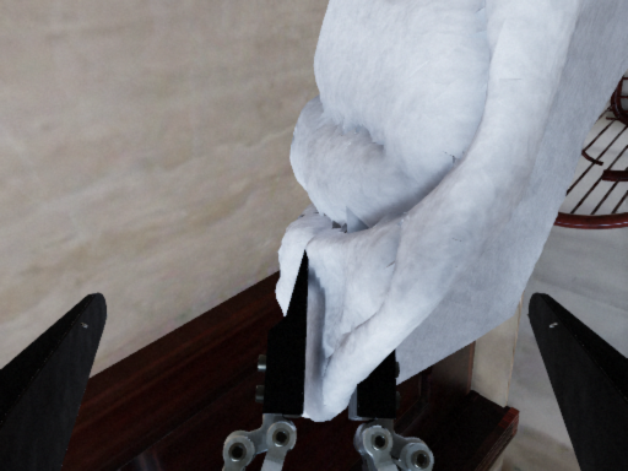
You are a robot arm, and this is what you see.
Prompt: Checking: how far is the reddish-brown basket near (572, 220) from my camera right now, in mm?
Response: approx. 560 millimeters

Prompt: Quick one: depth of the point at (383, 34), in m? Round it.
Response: approx. 0.14 meters

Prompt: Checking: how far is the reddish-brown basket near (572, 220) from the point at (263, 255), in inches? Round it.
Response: approx. 14 inches

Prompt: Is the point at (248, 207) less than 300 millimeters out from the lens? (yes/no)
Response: no

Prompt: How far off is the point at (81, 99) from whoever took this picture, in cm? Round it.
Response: approx. 32 centimeters

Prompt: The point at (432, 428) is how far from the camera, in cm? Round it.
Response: approx. 122 centimeters

